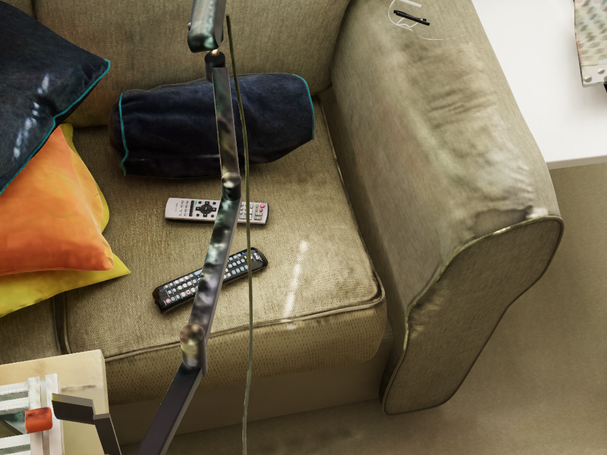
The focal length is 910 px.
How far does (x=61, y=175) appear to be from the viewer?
5.142ft

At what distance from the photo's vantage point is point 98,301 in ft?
5.282

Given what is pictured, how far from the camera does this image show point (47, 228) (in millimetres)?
1509

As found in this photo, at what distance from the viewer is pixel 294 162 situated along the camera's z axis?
1.823 meters

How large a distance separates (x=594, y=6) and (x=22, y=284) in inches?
49.04

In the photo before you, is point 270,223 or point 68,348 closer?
point 68,348

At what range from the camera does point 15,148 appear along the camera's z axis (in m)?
1.465

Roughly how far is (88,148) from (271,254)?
0.465m

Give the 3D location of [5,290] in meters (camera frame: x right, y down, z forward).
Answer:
(-0.497, 0.105, 1.510)

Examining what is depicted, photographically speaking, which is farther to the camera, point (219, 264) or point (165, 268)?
point (165, 268)

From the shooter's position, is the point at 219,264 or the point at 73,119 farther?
the point at 73,119

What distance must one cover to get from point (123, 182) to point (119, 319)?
318 mm

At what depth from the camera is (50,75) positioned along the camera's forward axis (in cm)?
153.0

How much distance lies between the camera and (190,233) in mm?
1701

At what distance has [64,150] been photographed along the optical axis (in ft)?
5.437

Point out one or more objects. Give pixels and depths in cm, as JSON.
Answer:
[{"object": "silver remote", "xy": [205, 208], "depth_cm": 171.4}, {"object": "black remote", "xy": [183, 290], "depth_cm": 159.3}, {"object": "glasses", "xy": [424, 27], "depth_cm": 170.5}]

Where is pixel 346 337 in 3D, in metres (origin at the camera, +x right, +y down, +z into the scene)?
(0.078, 0.198, 1.636)

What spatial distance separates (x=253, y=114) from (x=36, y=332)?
56.1cm
